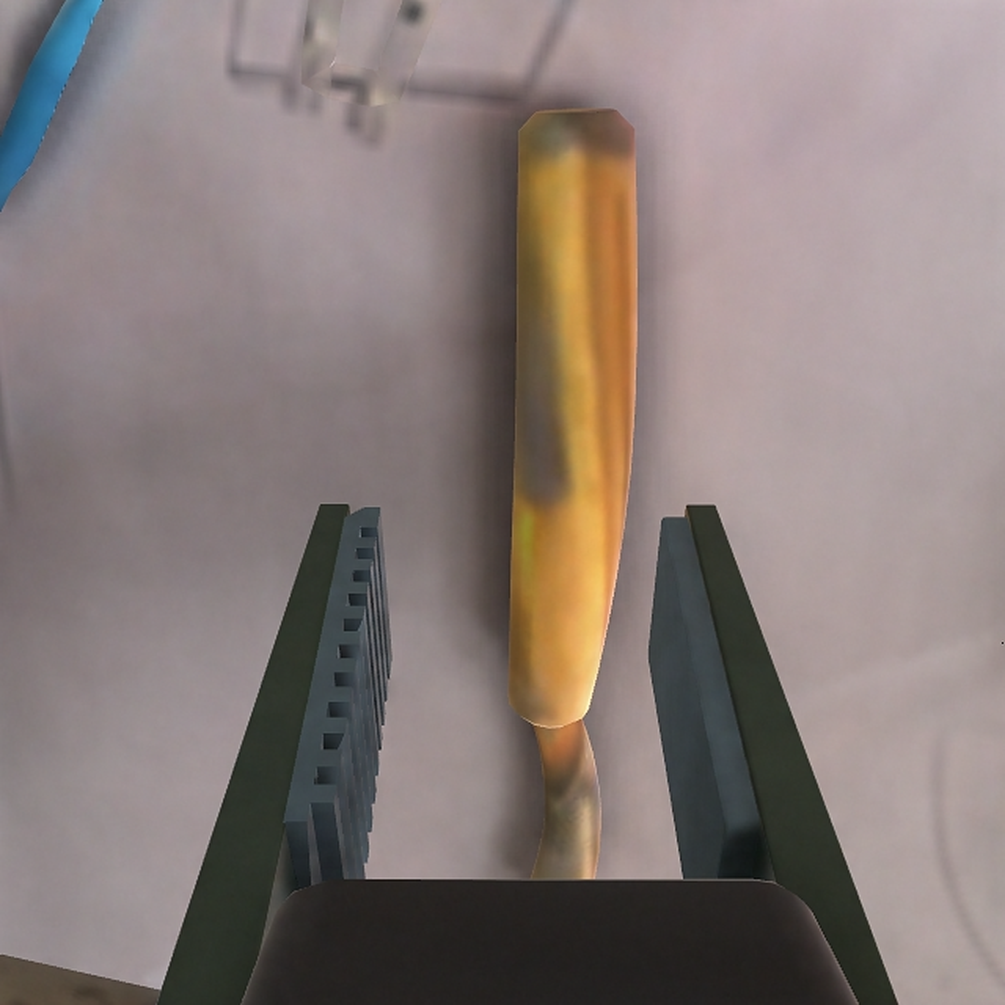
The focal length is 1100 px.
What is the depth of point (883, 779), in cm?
19.2
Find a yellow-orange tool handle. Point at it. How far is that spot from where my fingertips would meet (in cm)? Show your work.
Where the fingertips would meet: at (516, 587), depth ≈ 13.7 cm
Yellow-orange tool handle: at (569, 256), depth ≈ 14.9 cm
Forward = object depth − fingertip depth = 14.9 − 13.7 = 1.2 cm
Right of the fingertips ≈ 0.7 cm
Down from the fingertips ≈ -4.4 cm
Total distance = √(forward² + right² + down²) = √(1.2² + 0.7² + (-4.4)²) = 4.6 cm
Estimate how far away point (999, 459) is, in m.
0.17
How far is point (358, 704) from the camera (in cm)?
11.0
